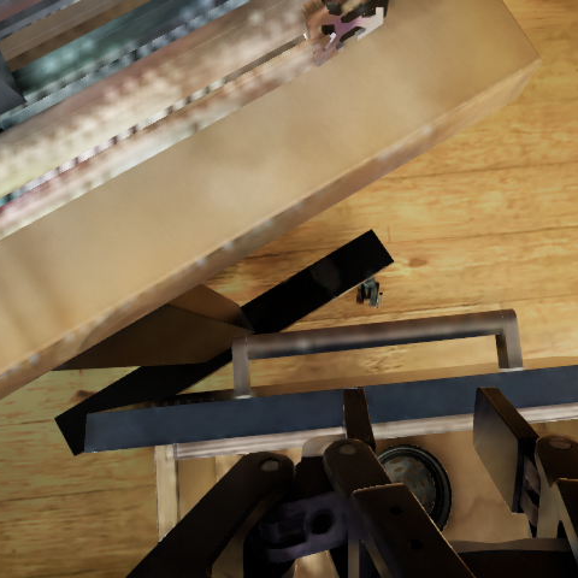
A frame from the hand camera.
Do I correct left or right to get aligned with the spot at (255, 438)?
left
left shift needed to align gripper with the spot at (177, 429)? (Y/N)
Y
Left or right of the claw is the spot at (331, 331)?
left
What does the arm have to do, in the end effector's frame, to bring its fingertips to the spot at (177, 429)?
107 millimetres to the left / 47 millimetres down / 88 millimetres forward
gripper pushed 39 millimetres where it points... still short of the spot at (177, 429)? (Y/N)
Y
